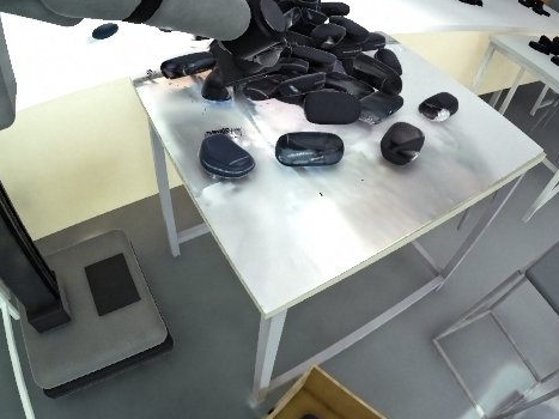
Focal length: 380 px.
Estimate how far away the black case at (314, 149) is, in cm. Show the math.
Physical size ≈ 13.8 cm
Endpoints: (275, 149), (344, 149)
Apparent size = 344 − 275 = 69 px
Depth = focal length × physical size ÷ apparent size = 380 × 13.8 ÷ 69 = 76.0 cm
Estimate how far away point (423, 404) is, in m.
1.21
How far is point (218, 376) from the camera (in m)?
1.17
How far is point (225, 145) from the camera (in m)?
0.70
